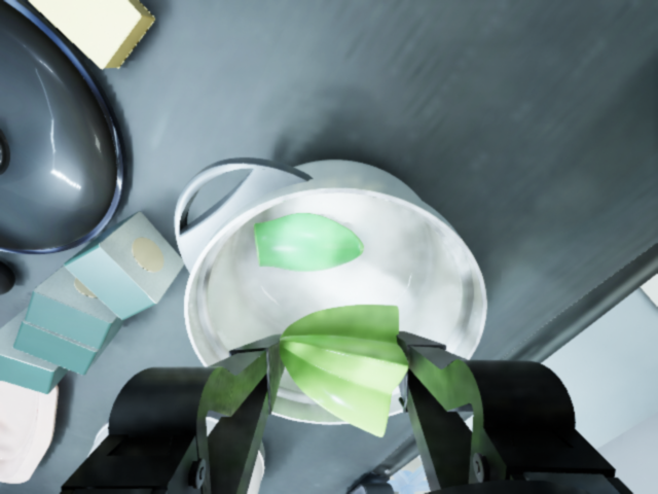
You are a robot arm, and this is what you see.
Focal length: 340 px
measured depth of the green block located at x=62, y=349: 17 centimeters
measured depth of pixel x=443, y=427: 11 centimeters
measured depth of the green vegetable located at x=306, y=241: 17 centimeters
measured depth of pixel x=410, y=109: 15 centimeters
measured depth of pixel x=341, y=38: 14 centimeters
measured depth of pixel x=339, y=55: 14 centimeters
